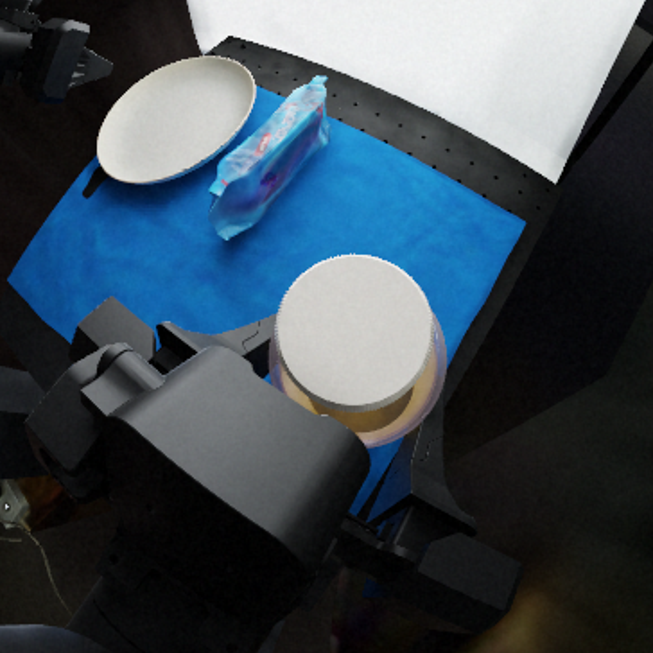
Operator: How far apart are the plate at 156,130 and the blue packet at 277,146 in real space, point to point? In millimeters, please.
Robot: 217 mm.
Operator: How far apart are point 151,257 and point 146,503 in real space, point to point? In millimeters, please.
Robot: 358 mm.
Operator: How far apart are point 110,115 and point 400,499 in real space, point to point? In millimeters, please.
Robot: 528 mm.
